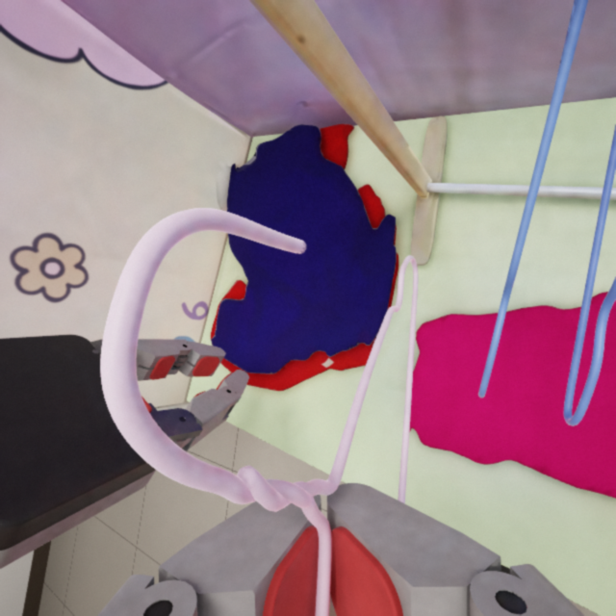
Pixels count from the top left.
How far apart are the blue wire hanger @ (x=520, y=243) and the red cloth @ (x=274, y=383) in real space, point to point? Report lengths in millimetres.
Answer: 488
distance from camera to the wooden drying rack @ (x=311, y=38)? Report lengths in millimetres.
Answer: 207
Out of pixel (x=530, y=553) and the blue wire hanger @ (x=520, y=243), which is closer in?
Answer: blue wire hanger @ (x=520, y=243)
The red cloth @ (x=274, y=383) is how far from the camera? Report lengths in millimetres.
Answer: 595
depth from camera for pixel (x=354, y=248)
Report lengths in millimetres.
Answer: 530
Say the depth of pixel (x=225, y=522). Report lengths in millimetres.
Answer: 101
I want to know how far pixel (x=463, y=548) is from the camera. Report lengths in millimetres.
Answer: 88
